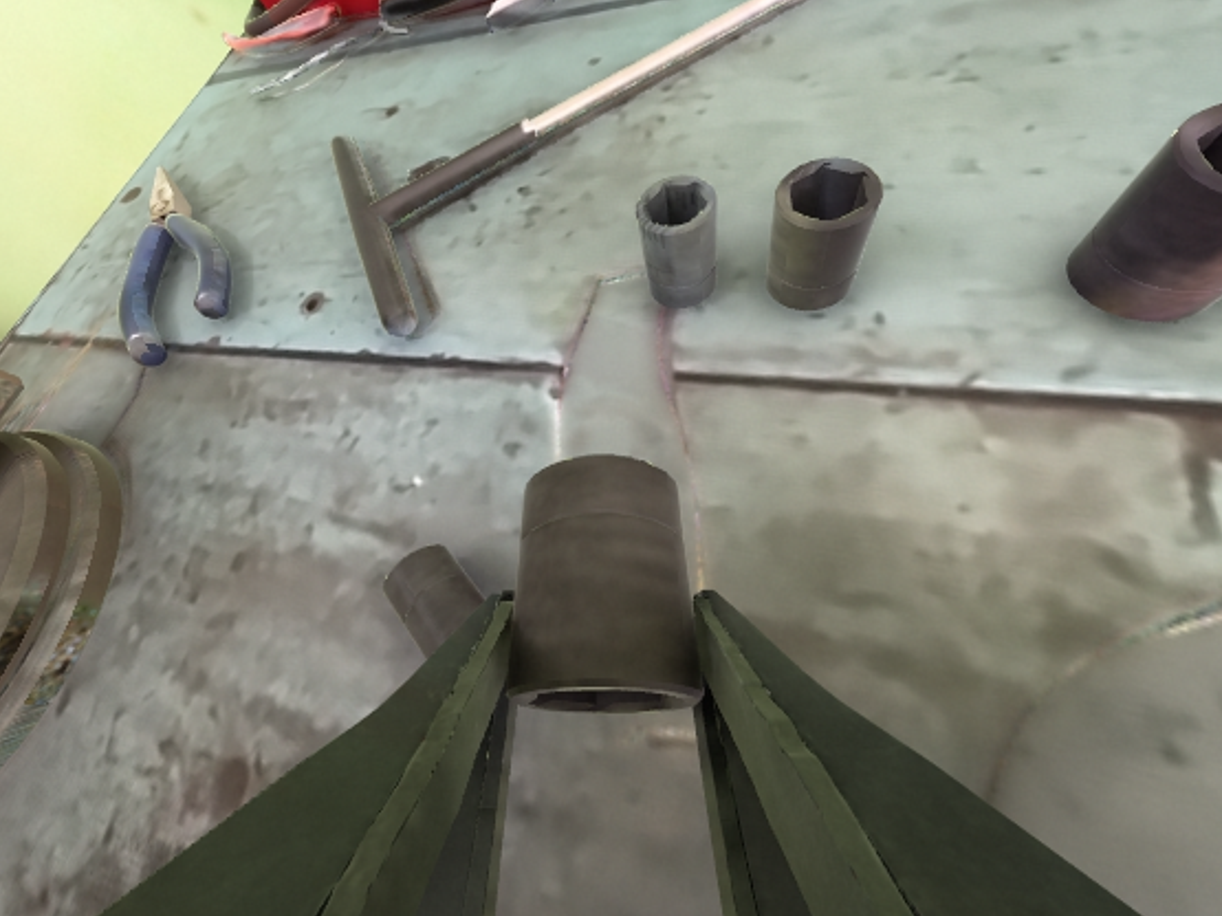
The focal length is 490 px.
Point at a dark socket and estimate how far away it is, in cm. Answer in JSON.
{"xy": [595, 575], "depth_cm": 7.6}
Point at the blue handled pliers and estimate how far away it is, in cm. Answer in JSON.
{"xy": [170, 219], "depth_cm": 28.1}
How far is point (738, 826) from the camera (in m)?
0.070
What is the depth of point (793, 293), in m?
0.163
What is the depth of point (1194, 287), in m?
0.126
